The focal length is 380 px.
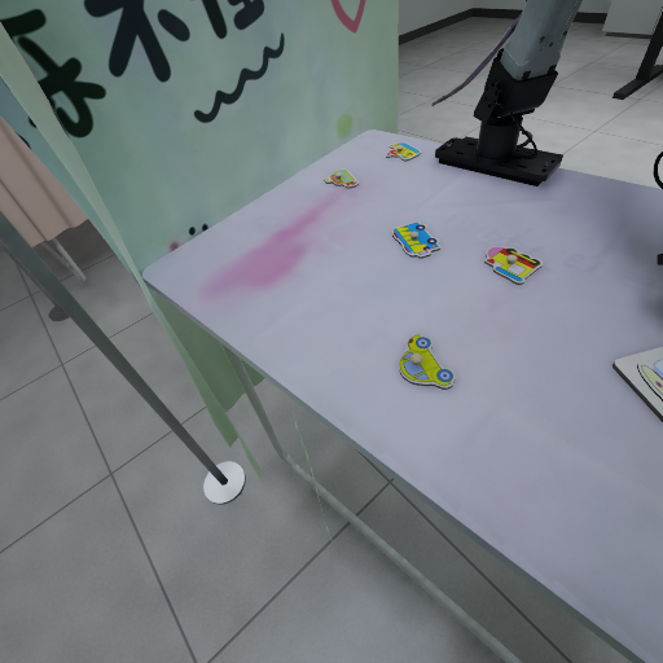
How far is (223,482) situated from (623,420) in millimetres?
997

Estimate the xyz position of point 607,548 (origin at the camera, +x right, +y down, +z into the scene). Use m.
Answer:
(0.204, 0.160, 0.282)

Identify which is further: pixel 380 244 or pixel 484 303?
pixel 380 244

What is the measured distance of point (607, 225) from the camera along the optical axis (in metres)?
0.528

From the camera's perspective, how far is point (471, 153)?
2.203 feet

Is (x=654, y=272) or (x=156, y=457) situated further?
(x=156, y=457)

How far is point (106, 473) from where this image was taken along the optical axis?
1.178 m

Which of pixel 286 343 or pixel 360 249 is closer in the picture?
pixel 286 343

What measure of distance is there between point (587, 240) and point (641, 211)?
109mm

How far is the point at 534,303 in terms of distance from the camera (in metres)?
0.450

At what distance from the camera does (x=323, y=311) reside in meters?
0.483

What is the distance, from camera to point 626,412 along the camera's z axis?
1.144 ft

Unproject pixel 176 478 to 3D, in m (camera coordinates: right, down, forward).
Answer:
(-0.462, 0.439, 1.140)

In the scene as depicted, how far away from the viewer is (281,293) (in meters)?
0.516

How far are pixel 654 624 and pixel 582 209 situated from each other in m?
0.509

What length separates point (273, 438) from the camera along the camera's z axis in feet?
3.365

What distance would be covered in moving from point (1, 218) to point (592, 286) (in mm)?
719
